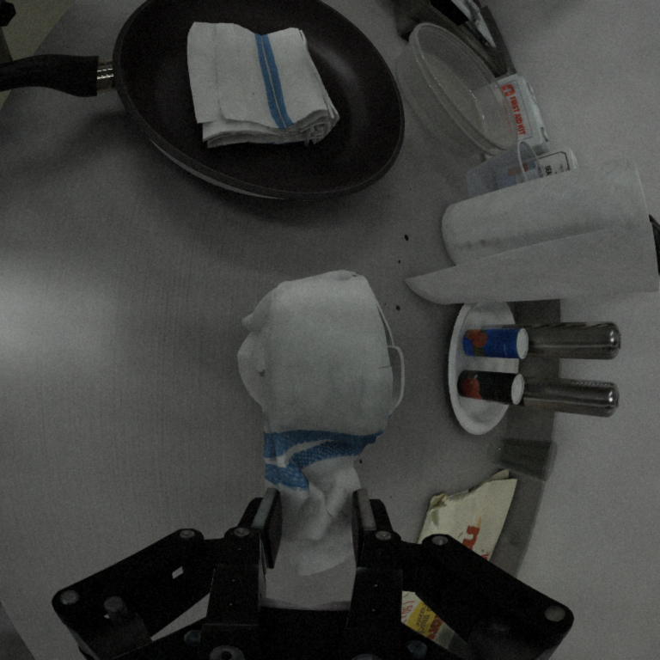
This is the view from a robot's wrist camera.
Prompt: Distance of the tall rounded cylinder at pixel (605, 397) from the lens in centimeters?
Response: ~30.5 centimetres

Prompt: Distance of the black spice shaker at pixel (484, 384) from the lens in centimeters?
Response: ~39.6 centimetres

Prompt: Distance of the spot at pixel (482, 541) from the lens in centimeters?
Response: ~50.0 centimetres

Prompt: Distance of the clear plastic container at pixel (443, 83) from the lens in centimeters?
Response: ~43.6 centimetres

Prompt: Distance of the white paper towel roll at pixel (545, 219) from the lens in centimeters?
Response: ~29.4 centimetres

